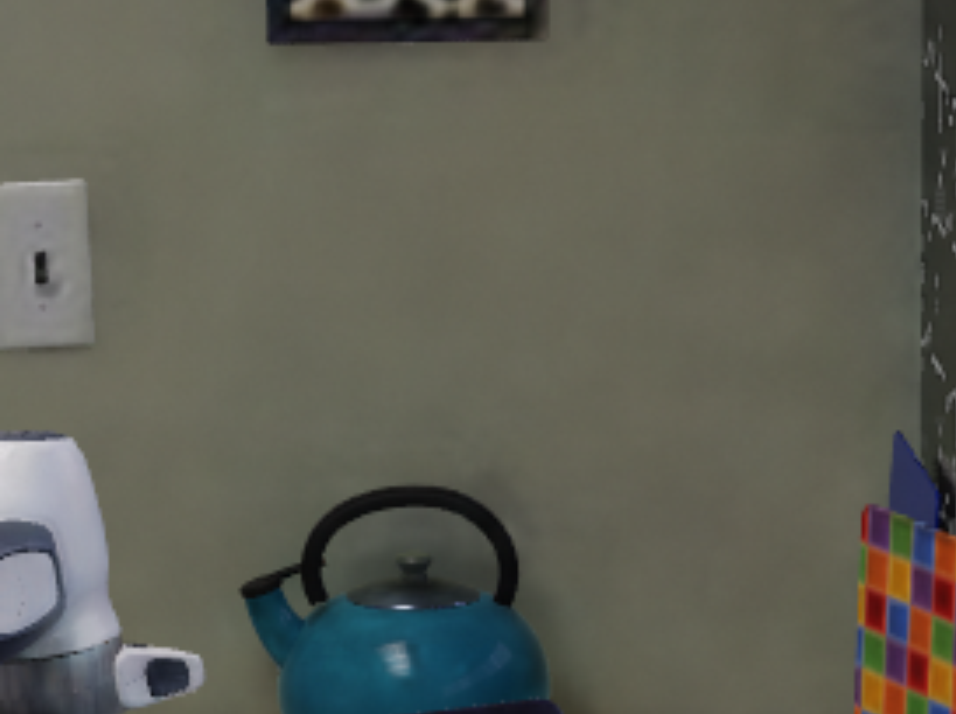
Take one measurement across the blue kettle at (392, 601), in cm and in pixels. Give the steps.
Physical size: about 19.8 cm
Endpoints: (248, 619), (518, 586)
Size in the image = sqrt((518 - 248)^2 + (619 - 586)^2) = 272 px
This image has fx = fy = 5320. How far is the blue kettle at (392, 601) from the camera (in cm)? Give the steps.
Distance = focal length * physical size / size in the image = 5320 * 19.8 / 272 = 387.3 cm
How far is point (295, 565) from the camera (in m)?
3.914
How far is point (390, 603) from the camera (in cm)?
389.0
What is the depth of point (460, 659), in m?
3.868
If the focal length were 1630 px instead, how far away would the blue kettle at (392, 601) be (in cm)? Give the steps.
Distance = focal length * physical size / size in the image = 1630 * 19.8 / 272 = 118.7 cm
